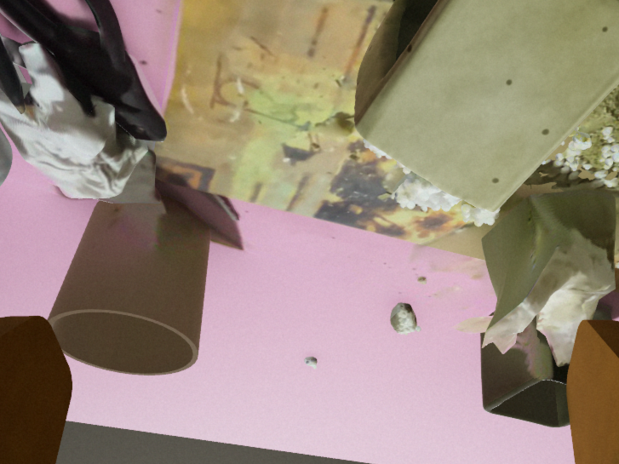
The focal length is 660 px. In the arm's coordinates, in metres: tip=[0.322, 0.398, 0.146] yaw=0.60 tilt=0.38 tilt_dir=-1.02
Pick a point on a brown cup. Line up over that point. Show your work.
Brown cup: pixel (115, 284)
Where the gripper would land: above the picture
Gap right in the picture ≈ -0.141 m
Gap up in the picture ≈ -0.214 m
Picture right, in the arm's axes = (cos(yaw), sin(yaw)) = (cos(0.60), sin(0.60)) = (0.825, 0.565)
Picture up, in the arm's axes = (-sin(yaw), cos(yaw)) = (-0.565, 0.825)
Move = gap right × picture right + gap up × picture up = -0.141 × (0.825, 0.565) + (-0.214) × (-0.565, 0.825) = (0.005, -0.256) m
Goal = tip + move = (0.322, 0.398) + (0.005, -0.256) = (0.327, 0.142) m
Length of the move = √(0.005² + (-0.256)²) = 0.256 m
Lined up already (within 0.02 m)? 0.256 ≥ 0.02, so no
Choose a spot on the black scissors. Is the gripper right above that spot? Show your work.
Black scissors: pixel (81, 59)
Where the gripper would land: above the picture
Gap right in the picture ≈ -0.133 m
Gap up in the picture ≈ -0.114 m
Picture right, in the arm's axes = (cos(yaw), sin(yaw)) = (cos(0.60), sin(0.60)) = (0.825, 0.565)
Picture up, in the arm's axes = (-sin(yaw), cos(yaw)) = (-0.565, 0.825)
Move = gap right × picture right + gap up × picture up = -0.133 × (0.825, 0.565) + (-0.114) × (-0.565, 0.825) = (-0.045, -0.169) m
Goal = tip + move = (0.322, 0.398) + (-0.045, -0.169) = (0.277, 0.229) m
Length of the move = √((-0.045)² + (-0.169)²) = 0.175 m
Lined up (within 0.02 m)? 0.175 ≥ 0.02, so no
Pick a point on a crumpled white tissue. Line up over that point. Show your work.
Crumpled white tissue: pixel (71, 157)
Where the gripper would land: above the picture
Gap right in the picture ≈ -0.151 m
Gap up in the picture ≈ -0.156 m
Picture right, in the arm's axes = (cos(yaw), sin(yaw)) = (cos(0.60), sin(0.60)) = (0.825, 0.565)
Picture up, in the arm's axes = (-sin(yaw), cos(yaw)) = (-0.565, 0.825)
Move = gap right × picture right + gap up × picture up = -0.151 × (0.825, 0.565) + (-0.156) × (-0.565, 0.825) = (-0.036, -0.214) m
Goal = tip + move = (0.322, 0.398) + (-0.036, -0.214) = (0.286, 0.184) m
Length of the move = √((-0.036)² + (-0.214)²) = 0.217 m
Lined up already (within 0.02 m)? 0.217 ≥ 0.02, so no
